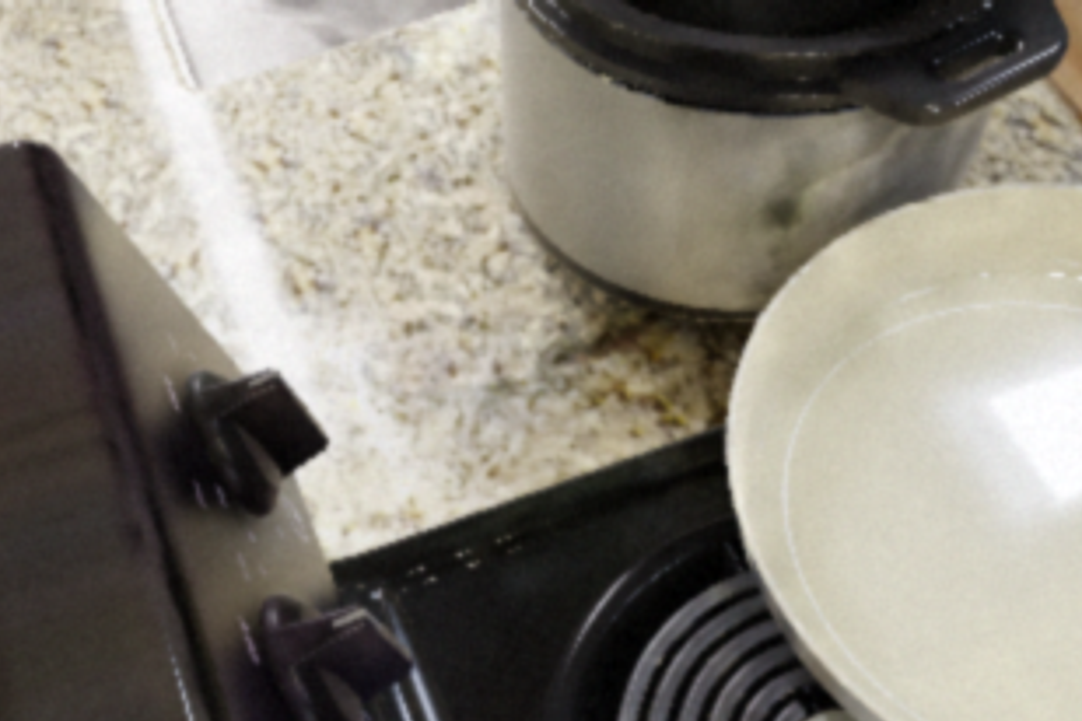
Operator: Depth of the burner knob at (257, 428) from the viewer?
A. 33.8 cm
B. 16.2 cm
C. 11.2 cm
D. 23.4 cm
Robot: A. 33.8 cm
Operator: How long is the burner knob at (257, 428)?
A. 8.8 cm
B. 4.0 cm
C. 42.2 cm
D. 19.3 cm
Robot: B. 4.0 cm
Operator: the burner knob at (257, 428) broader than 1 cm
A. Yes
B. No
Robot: A. Yes
